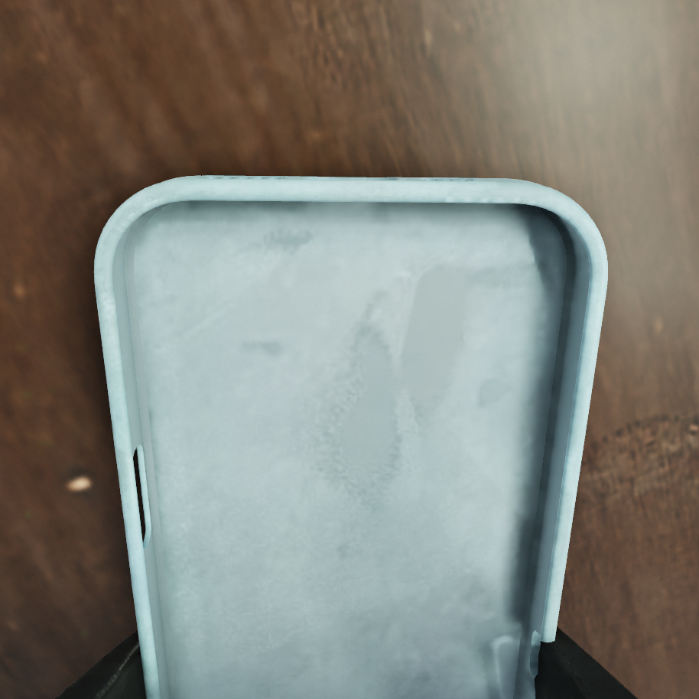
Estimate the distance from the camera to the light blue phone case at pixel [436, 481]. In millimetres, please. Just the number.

108

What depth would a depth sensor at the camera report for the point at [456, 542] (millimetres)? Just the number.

113

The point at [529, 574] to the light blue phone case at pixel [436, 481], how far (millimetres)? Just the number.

28

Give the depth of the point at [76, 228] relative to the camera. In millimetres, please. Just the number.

113

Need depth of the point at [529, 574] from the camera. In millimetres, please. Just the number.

116

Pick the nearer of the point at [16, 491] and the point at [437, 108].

point at [437, 108]

